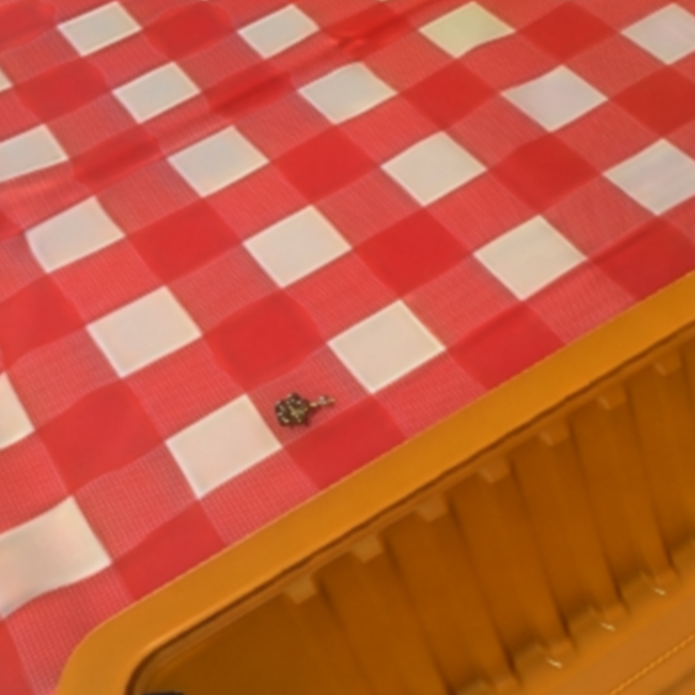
| closest between the spot at pixel [214, 618] and the spot at pixel [631, 544] | the spot at pixel [214, 618] |
| the spot at pixel [189, 643] observed depth | 8.8 inches |
| depth excess of the spot at pixel [581, 613] over the spot at pixel [402, 517] | 1.5 inches |
| real distance the spot at pixel [631, 544] to the spot at pixel [189, 643] | 4.1 inches |
| estimated 3D distance, the spot at pixel [402, 517] to the spot at pixel [214, 618] | 1.6 inches |
| the spot at pixel [535, 661] camera distance | 10.5 inches |
| spatial distance the spot at pixel [581, 613] to the spot at pixel [535, 661] | 0.6 inches |
